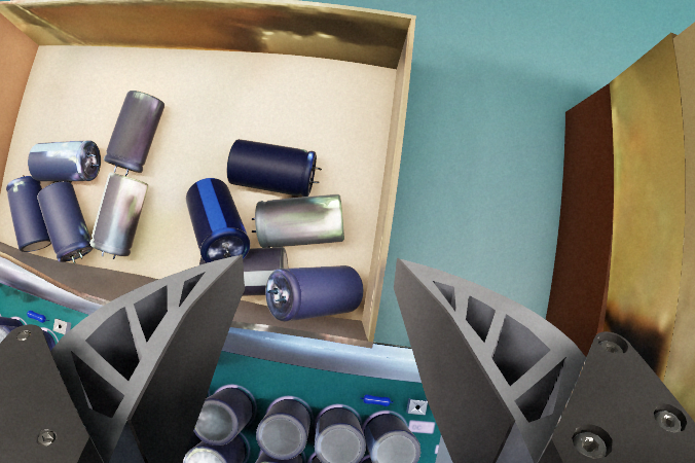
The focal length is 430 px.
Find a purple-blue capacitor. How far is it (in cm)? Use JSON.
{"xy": [322, 292], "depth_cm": 27.5}
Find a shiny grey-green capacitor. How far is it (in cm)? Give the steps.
Position in the image: (311, 228)
Opposite edges: (255, 225), (343, 217)
Span in pixels = √((343 - 255)² + (225 - 217)²) = 88 px
True span ≈ 6.2 cm
Depth = focal length × true span / span in pixels = 430 × 6.2 / 88 = 30.3 cm
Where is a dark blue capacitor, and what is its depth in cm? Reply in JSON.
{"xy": [211, 233], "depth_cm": 27.4}
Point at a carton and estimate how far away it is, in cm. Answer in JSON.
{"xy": [646, 283], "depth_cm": 20.0}
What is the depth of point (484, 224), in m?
0.33
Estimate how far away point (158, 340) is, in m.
0.07
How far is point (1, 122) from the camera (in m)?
0.33
